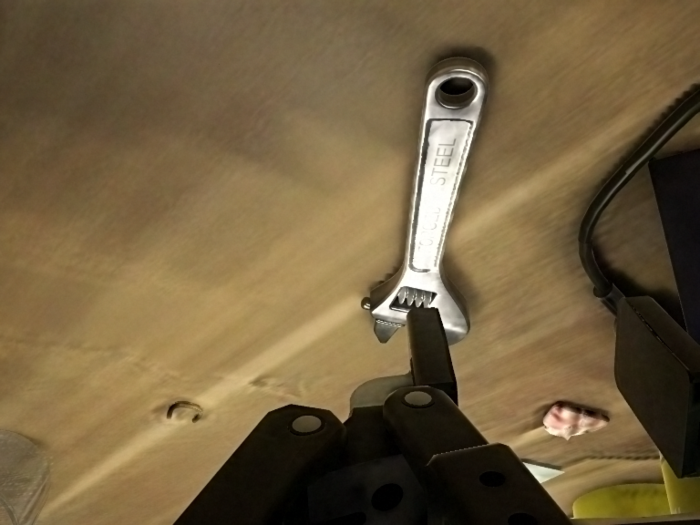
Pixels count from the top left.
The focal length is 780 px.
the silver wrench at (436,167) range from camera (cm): 23.5
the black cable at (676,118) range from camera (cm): 21.6
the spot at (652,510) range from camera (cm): 46.3
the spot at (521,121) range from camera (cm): 22.7
